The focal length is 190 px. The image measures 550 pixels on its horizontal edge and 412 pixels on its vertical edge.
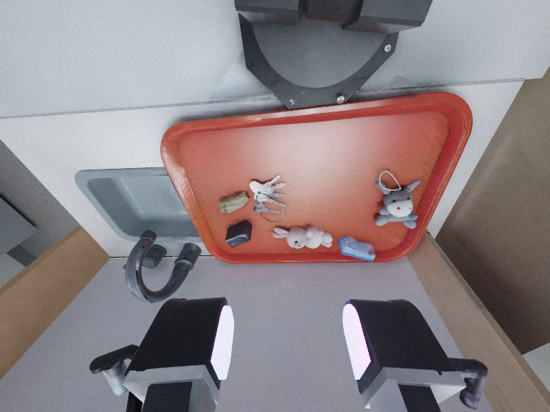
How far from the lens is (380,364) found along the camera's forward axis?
6.9 centimetres

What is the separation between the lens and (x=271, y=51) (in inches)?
5.87

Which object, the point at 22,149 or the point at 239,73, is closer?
the point at 239,73

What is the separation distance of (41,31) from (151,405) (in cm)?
38.7

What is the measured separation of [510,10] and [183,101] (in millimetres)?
359

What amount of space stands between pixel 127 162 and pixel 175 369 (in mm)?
349

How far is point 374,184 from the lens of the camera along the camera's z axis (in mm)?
300

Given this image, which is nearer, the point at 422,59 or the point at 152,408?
the point at 152,408

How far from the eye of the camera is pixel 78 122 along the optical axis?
0.927ft

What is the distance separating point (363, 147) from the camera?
26.7 cm

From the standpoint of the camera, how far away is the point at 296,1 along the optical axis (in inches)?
3.93

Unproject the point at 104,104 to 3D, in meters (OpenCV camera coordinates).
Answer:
(-0.236, -0.141, 0.268)

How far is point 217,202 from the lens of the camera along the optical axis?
34.6cm

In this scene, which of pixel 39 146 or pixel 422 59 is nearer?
pixel 422 59

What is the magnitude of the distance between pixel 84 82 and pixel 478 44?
46.5 centimetres

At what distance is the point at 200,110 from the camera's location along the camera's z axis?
259 millimetres

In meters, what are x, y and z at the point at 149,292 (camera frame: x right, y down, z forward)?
(-0.202, 0.140, 0.311)

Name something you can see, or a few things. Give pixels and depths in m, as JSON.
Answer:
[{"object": "blue sponge", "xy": [364, 249], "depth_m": 0.360}, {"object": "pink plush rabbit", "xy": [310, 237], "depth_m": 0.348}, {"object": "gray plush animal", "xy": [404, 205], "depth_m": 0.276}, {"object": "black box-shaped pouch", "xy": [244, 234], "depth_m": 0.337}]
